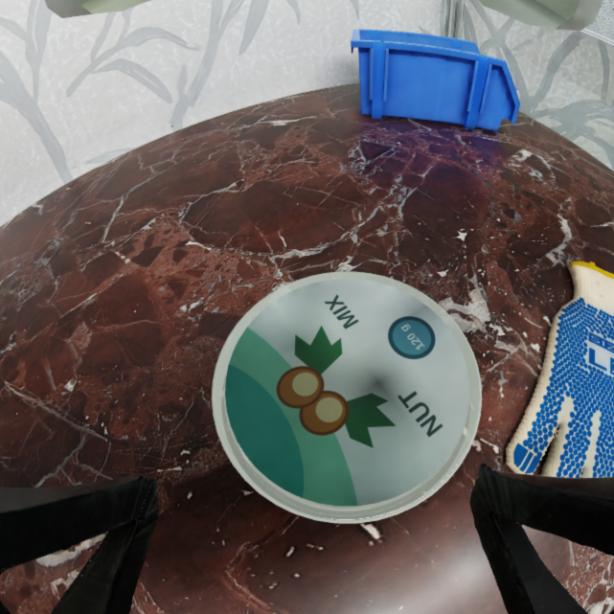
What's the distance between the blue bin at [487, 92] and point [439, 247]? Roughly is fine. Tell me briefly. The vector from the blue bin at [487, 92] to point [439, 247] has a length of 28 centimeters.
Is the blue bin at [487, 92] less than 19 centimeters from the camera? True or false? False.
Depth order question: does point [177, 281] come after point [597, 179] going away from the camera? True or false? False.
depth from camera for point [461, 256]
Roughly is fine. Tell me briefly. Point [461, 256] has a depth from the camera of 23 centimeters.
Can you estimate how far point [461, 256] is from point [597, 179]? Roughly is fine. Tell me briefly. Point [597, 179] and point [461, 256] are 33 centimeters apart.
